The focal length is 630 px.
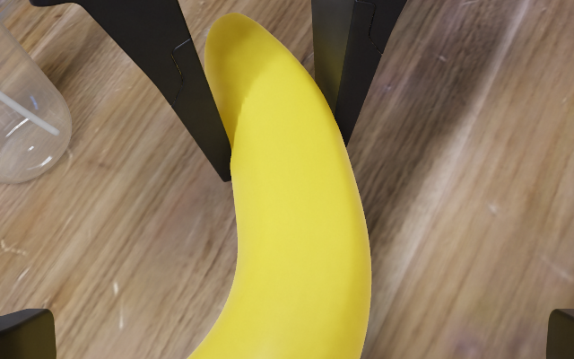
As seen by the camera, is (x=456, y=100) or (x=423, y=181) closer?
(x=423, y=181)

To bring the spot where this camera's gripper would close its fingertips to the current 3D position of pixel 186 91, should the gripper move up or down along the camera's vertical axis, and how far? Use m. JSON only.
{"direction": "up", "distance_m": 0.050}

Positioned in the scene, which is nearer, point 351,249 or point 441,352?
point 351,249

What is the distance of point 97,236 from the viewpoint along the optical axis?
0.298m

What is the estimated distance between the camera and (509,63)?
289 mm

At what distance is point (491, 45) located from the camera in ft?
0.980

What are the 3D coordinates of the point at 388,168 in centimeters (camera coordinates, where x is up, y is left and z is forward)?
(0.5, -4.5, 27.4)

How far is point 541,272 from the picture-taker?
0.746ft

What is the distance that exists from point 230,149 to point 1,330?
93mm

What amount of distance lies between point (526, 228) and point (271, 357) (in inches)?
5.76

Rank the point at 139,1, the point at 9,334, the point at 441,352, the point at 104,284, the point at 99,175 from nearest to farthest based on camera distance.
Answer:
the point at 9,334, the point at 139,1, the point at 441,352, the point at 104,284, the point at 99,175

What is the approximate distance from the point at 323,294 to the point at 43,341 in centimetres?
5.9

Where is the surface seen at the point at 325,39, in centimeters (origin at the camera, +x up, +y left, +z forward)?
(4.0, -1.1, 17.7)

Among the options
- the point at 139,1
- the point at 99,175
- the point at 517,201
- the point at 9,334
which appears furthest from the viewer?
the point at 99,175

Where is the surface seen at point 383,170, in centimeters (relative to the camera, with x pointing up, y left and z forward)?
(0.4, -4.2, 27.4)

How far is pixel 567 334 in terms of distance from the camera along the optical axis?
0.101 m

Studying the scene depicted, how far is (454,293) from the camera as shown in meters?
0.232

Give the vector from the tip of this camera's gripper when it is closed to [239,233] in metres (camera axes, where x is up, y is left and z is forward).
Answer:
(0.014, 0.015, 0.053)

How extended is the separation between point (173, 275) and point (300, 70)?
12.9 cm

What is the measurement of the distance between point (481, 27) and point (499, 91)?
0.145 ft

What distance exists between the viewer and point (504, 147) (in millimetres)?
263

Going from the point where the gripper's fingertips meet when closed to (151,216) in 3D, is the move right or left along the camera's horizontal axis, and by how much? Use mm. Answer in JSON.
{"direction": "left", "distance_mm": 67}

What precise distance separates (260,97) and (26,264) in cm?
18.5

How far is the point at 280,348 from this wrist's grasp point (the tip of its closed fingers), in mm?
22

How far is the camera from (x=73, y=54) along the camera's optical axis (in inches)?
15.45

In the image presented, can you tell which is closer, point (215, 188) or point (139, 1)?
point (139, 1)

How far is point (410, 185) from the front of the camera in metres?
0.265
